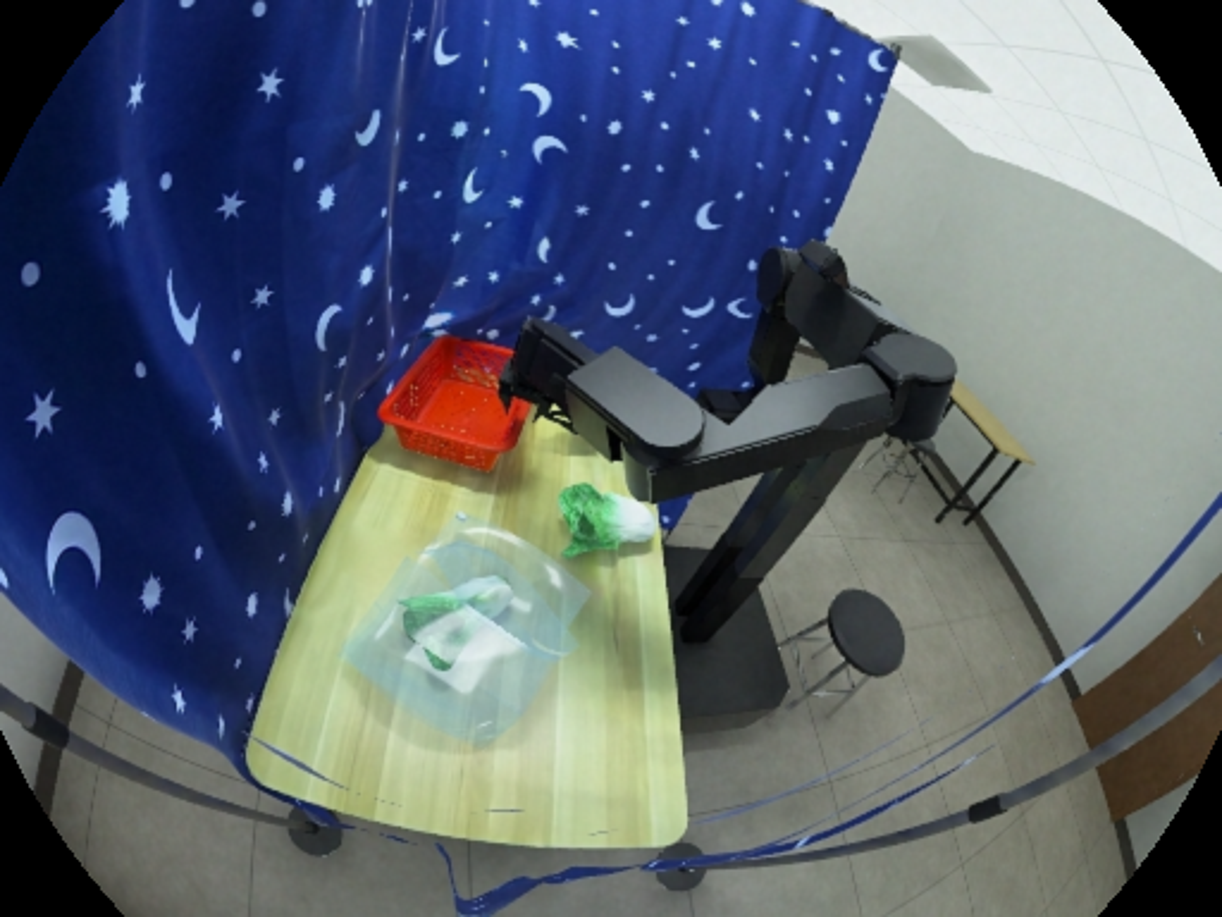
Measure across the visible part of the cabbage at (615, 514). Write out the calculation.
Actual span ≈ 14.7 cm
Endpoints: (568, 521), (649, 509)
Apparent span = sqrt((649 - 568)^2 + (521 - 509)^2) = 82 px
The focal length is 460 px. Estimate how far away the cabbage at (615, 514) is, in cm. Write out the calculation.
Distance = focal length * actual span / apparent span = 460 * 14.7 / 82 = 82.5 cm
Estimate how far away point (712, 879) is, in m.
0.913
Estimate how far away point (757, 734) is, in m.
1.324
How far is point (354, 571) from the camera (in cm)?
63.4
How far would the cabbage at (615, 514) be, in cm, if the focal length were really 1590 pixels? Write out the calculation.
Distance = focal length * actual span / apparent span = 1590 * 14.7 / 82 = 285.0 cm
